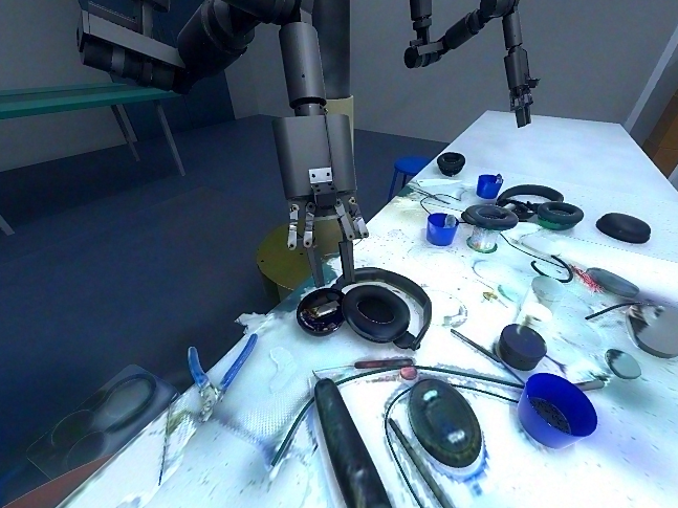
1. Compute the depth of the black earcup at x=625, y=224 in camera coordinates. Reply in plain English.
The black earcup at x=625, y=224 sits 57.2 cm from the camera.
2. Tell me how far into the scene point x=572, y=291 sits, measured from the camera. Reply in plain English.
Point x=572, y=291 is at a depth of 46.9 cm.
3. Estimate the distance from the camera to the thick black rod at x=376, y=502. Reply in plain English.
The camera sees the thick black rod at x=376, y=502 at a depth of 24.3 cm.
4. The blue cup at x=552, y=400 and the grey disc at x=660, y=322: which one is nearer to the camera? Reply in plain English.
Looking at the blue cup at x=552, y=400 and the grey disc at x=660, y=322, the camera sits closer to the blue cup.
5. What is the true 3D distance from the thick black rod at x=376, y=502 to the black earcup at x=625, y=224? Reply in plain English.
The black earcup at x=625, y=224 lies at a distance from the thick black rod at x=376, y=502 of about 73.3 cm.
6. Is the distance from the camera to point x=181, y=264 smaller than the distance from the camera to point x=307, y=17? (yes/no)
no
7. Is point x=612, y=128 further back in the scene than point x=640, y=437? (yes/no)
yes
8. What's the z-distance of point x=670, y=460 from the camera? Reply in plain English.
From the viewpoint of this photo, point x=670, y=460 is 27.3 cm away.
